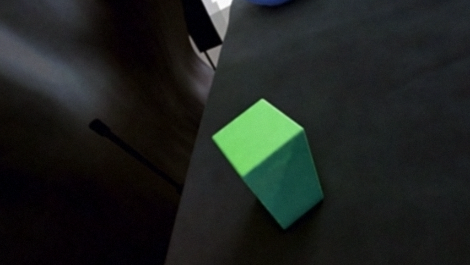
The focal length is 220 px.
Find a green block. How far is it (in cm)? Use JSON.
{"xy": [272, 139], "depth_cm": 8.2}
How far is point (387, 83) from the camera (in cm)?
15.1
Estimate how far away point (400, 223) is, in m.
0.103
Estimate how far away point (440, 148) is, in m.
0.114
